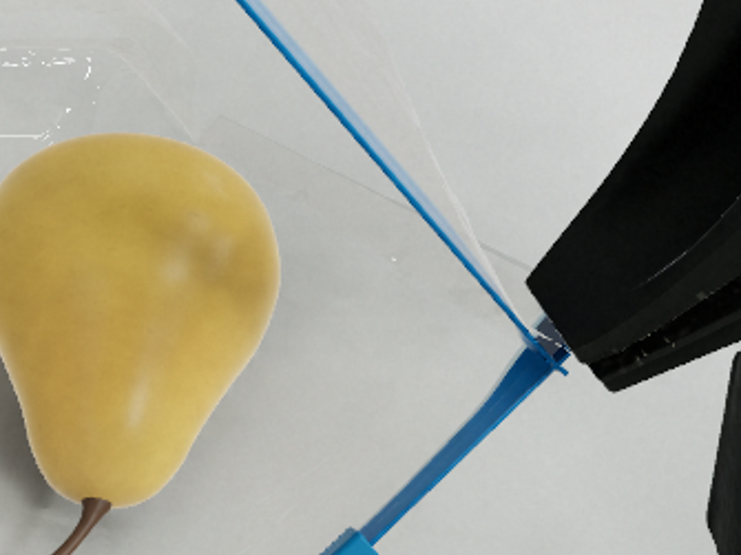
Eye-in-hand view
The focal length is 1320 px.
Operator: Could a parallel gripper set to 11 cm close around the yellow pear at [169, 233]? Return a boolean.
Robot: true
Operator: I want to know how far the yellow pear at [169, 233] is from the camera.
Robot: Maybe 29.2 cm.
